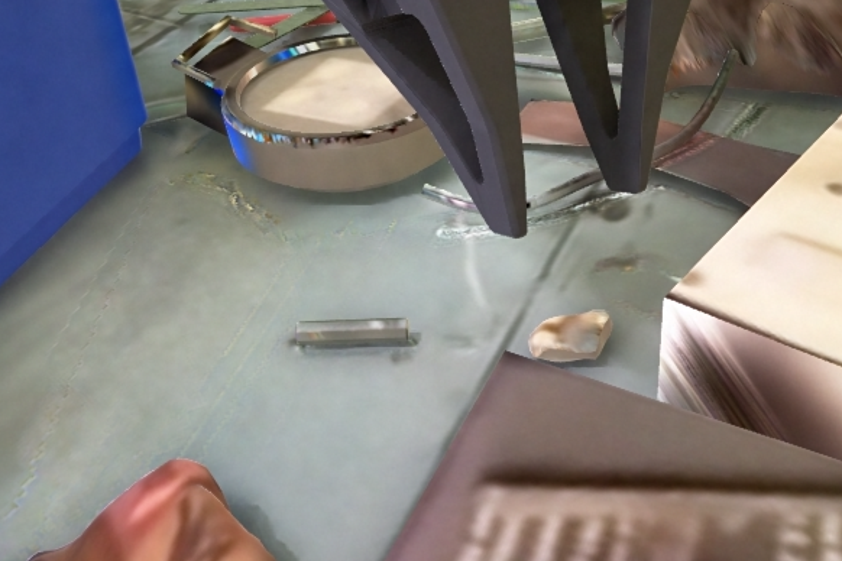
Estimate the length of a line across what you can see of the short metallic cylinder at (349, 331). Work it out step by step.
Real size ~ 3.4 cm
Opposite edges: (295, 333), (409, 329)
Size in pixels = sqrt((409 - 295)**2 + (333 - 329)**2) = 114 px
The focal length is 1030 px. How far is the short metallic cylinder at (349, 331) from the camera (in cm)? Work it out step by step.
Distance = focal length * real size / size in pixels = 1030 * 3.4 / 114 = 30.7 cm
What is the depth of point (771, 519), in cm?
18.7
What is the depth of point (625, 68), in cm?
25.6
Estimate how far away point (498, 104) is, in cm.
23.0
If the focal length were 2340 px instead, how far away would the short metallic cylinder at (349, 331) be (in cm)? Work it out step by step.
Distance = focal length * real size / size in pixels = 2340 * 3.4 / 114 = 69.8 cm
